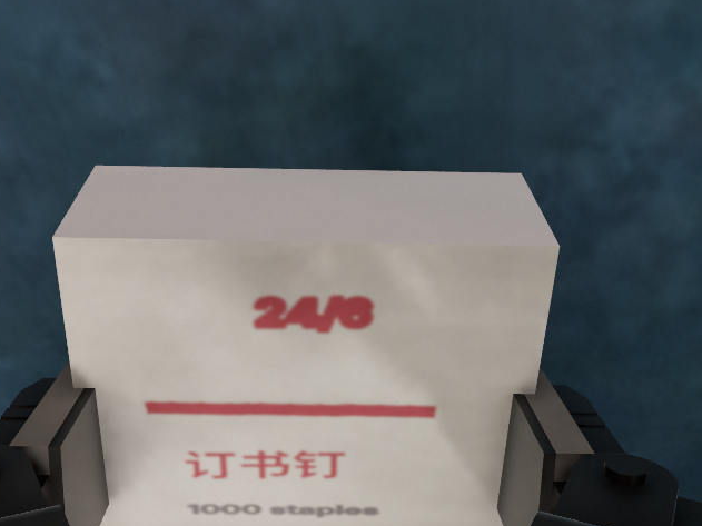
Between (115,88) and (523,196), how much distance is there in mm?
116

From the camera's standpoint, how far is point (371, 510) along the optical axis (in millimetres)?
143

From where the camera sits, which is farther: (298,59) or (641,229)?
(641,229)

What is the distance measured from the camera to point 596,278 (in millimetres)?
241

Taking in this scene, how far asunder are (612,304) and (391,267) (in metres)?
0.14

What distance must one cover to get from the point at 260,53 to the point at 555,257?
11.0 centimetres

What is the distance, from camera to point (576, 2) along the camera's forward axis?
0.21m

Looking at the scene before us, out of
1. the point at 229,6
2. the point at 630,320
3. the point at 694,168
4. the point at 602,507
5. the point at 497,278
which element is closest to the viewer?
the point at 602,507

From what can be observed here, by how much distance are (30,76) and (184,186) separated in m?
0.10

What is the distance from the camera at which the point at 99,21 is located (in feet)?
0.67

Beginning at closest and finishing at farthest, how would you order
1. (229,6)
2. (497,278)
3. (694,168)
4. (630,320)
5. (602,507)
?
1. (602,507)
2. (497,278)
3. (229,6)
4. (694,168)
5. (630,320)

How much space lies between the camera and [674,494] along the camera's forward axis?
0.342 ft

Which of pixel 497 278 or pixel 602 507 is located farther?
pixel 497 278

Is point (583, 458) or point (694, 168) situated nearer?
point (583, 458)

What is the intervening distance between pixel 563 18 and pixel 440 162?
45mm

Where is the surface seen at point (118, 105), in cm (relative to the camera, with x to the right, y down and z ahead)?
(-5.6, -3.8, 21.3)

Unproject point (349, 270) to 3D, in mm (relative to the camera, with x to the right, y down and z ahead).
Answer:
(0, 1, 122)

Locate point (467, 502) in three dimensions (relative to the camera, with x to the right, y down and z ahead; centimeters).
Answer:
(1.9, 3.8, 14.2)

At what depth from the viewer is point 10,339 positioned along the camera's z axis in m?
0.24

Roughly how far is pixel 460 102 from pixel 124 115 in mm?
82

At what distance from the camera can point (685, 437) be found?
0.27 meters

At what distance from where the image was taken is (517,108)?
0.714ft

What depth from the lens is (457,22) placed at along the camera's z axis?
207 millimetres
